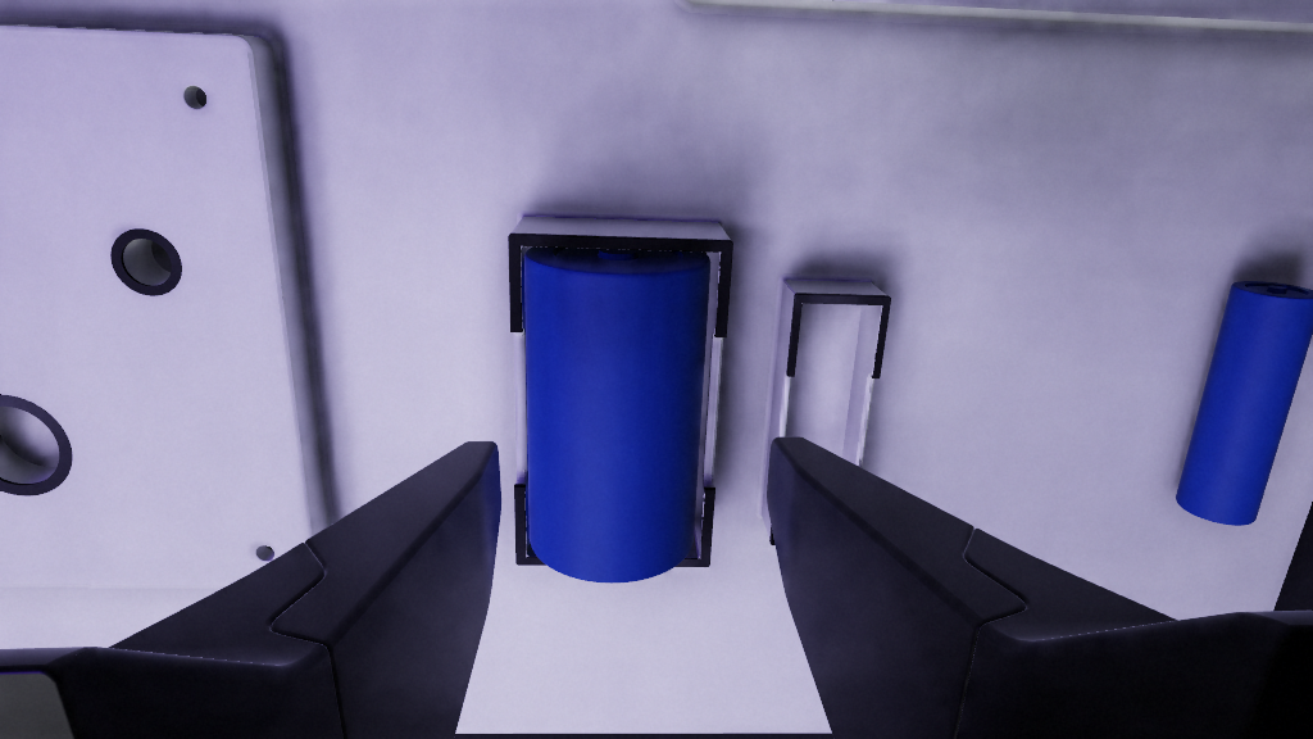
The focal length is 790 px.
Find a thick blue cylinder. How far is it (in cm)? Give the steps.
Location: (609, 367)
Edge pixels: (527, 413), (701, 418)
Size in the image = sqrt((701 - 527)^2 + (418 - 413)^2) = 174 px
True size: about 3.1 cm
Depth = focal length * true size / size in the image = 790 * 3.1 / 174 = 14.1 cm
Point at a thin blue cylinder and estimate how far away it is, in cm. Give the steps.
Location: (1254, 353)
Edge pixels: (1215, 522), (1278, 283)
Size in the image = sqrt((1278 - 1215)^2 + (522 - 283)^2) = 247 px
True size: about 5.1 cm
Depth = focal length * true size / size in the image = 790 * 5.1 / 247 = 16.3 cm
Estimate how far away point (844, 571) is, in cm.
8.1
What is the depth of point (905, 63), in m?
0.147
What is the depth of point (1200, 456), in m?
0.168
